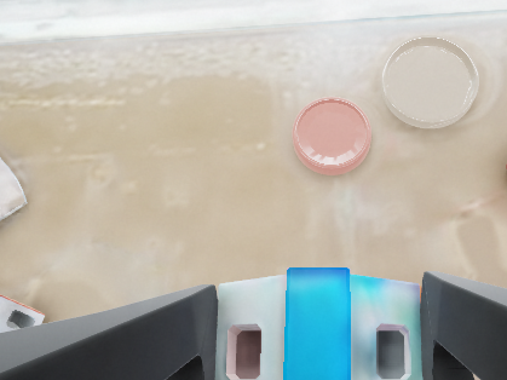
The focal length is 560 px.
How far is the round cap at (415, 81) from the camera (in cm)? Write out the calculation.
Actual size ≈ 4.0 cm
Edges: (381, 81), (479, 81)
Apparent size = 479 − 381 = 98 px
Distance = focal length × actual size / apparent size = 560 × 4.0 / 98 = 22.9 cm
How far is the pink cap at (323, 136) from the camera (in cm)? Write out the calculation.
Actual size ≈ 3.2 cm
Edges: (291, 136), (371, 136)
Apparent size = 371 − 291 = 80 px
Distance = focal length × actual size / apparent size = 560 × 3.2 / 80 = 22.4 cm
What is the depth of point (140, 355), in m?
0.064
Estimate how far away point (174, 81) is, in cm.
23.8
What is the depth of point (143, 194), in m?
0.227
